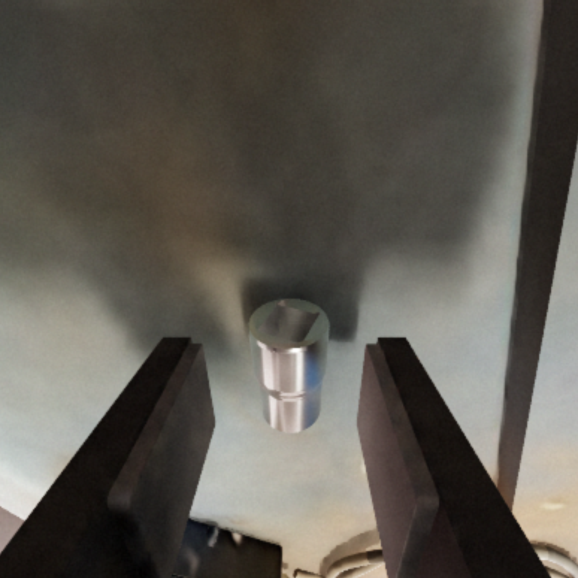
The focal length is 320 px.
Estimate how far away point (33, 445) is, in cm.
13.8
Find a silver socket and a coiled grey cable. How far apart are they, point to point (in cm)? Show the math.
Silver socket: at (294, 371), depth ≈ 8.1 cm
Coiled grey cable: at (365, 560), depth ≈ 17.9 cm
Gap across the image ≈ 13.6 cm
Depth gap = 17.9 - 8.1 = 9.8 cm
Total distance = sqrt(gap across the image^2 + depth gap^2) = sqrt(13.6^2 + 9.8^2) = 16.8 cm
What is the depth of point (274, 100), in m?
0.067
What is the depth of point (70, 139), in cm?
7.2
